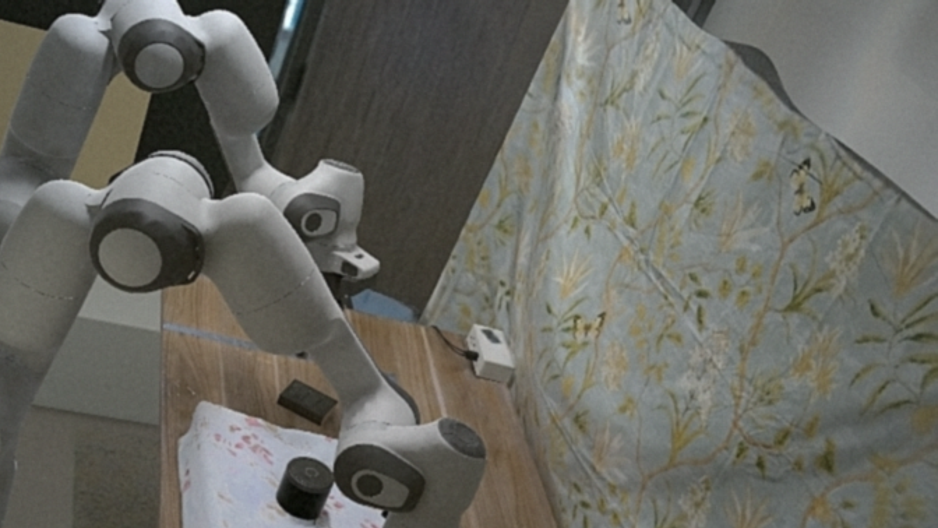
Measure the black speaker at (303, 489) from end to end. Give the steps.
Real span ≈ 9.8 cm
Edge pixels: (293, 516), (316, 459)
Span in pixels = √((316 - 293)² + (516 - 459)²) = 61 px
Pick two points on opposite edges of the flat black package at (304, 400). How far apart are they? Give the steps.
Real span ≈ 9.8 cm
Edge pixels: (283, 389), (330, 414)
Span in pixels = √((330 - 283)² + (414 - 389)²) = 53 px
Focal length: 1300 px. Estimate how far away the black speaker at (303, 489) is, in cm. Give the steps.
Depth = focal length × real span / span in pixels = 1300 × 9.8 / 61 = 208.9 cm
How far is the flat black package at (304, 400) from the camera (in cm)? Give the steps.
Depth = focal length × real span / span in pixels = 1300 × 9.8 / 53 = 240.4 cm
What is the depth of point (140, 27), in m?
1.774
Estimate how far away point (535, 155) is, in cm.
272.5
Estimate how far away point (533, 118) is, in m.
2.717
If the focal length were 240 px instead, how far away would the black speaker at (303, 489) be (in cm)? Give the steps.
Depth = focal length × real span / span in pixels = 240 × 9.8 / 61 = 38.6 cm
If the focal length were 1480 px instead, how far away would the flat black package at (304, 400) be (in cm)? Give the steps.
Depth = focal length × real span / span in pixels = 1480 × 9.8 / 53 = 273.7 cm
